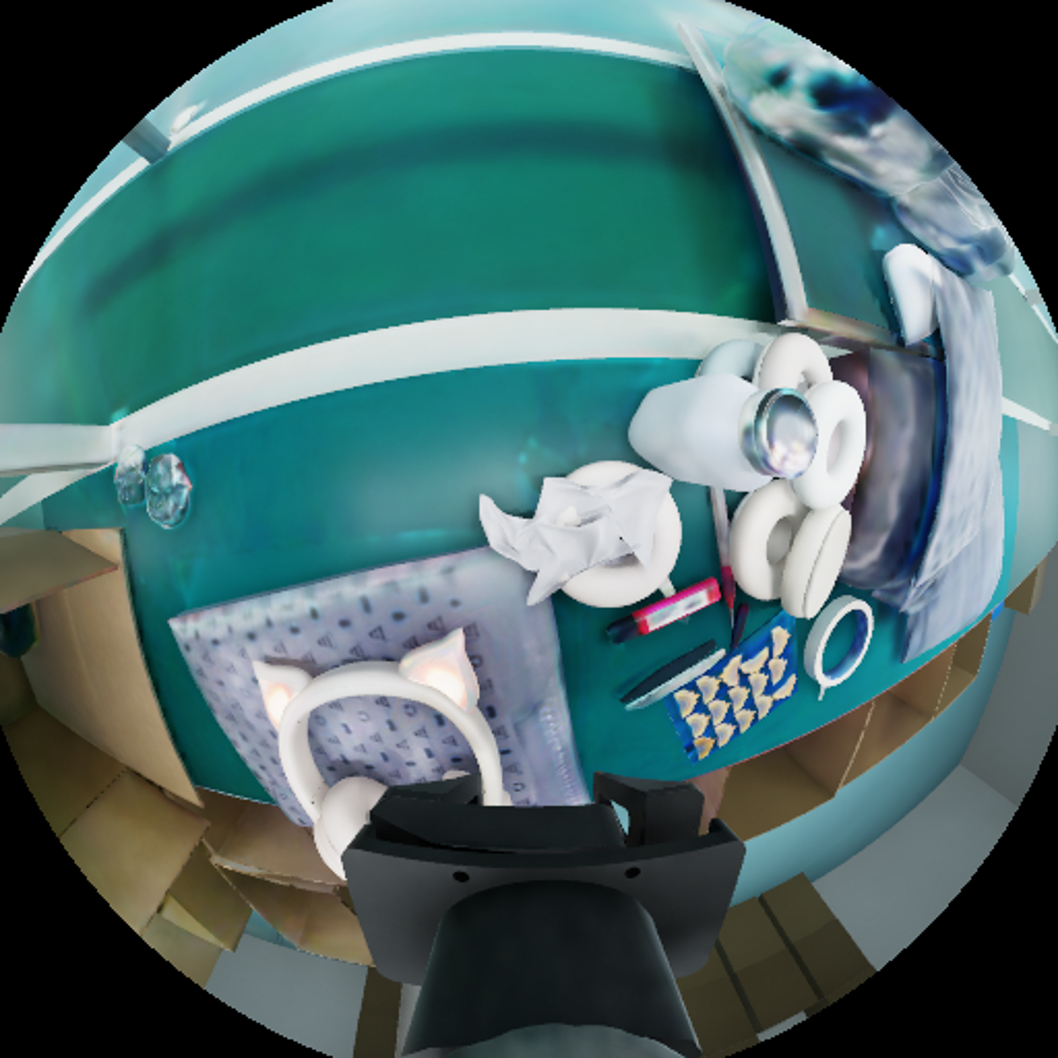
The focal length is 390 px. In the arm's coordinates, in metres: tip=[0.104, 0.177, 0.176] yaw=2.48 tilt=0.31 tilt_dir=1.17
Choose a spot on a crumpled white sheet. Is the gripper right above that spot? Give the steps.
Crumpled white sheet: at (637, 517)
Going straight down, the gripper lands at: (523, 684)
Error right in the image ~ 0.067 m
Error up in the image ~ 0.118 m
Image right, in the arm's axes = (cos(yaw), sin(yaw)) = (cos(2.48), sin(2.48)) = (-0.789, 0.614)
Image up, in the arm's axes = (-sin(yaw), cos(yaw)) = (-0.614, -0.789)
Move = error right * image right + error up * image up = 0.067 * (-0.789, 0.614) + 0.118 * (-0.614, -0.789) = (-0.125, -0.052) m
Goal = tip + move = (0.104, 0.177) + (-0.125, -0.052) = (-0.021, 0.125) m
Distance to move = sqrt((-0.125)**2 + (-0.052)**2) = 0.135 m
Lined up (within 0.02 m)? 0.135 >= 0.02, so no
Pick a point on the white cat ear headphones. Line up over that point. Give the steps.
White cat ear headphones: at (337, 808)
Going straight down, the gripper lands at: (523, 684)
Error right in the image ~ -0.134 m
Error up in the image ~ -0.077 m
Image right, in the arm's axes = (cos(yaw), sin(yaw)) = (cos(2.48), sin(2.48)) = (-0.789, 0.614)
Image up, in the arm's axes = (-sin(yaw), cos(yaw)) = (-0.614, -0.789)
Move = error right * image right + error up * image up = -0.134 * (-0.789, 0.614) + (-0.077) * (-0.614, -0.789) = (0.153, -0.022) m
Goal = tip + move = (0.104, 0.177) + (0.153, -0.022) = (0.257, 0.155) m
Distance to move = sqrt(0.153**2 + (-0.022)**2) = 0.155 m
Lined up before moving (within 0.02 m)? 0.155 >= 0.02, so no
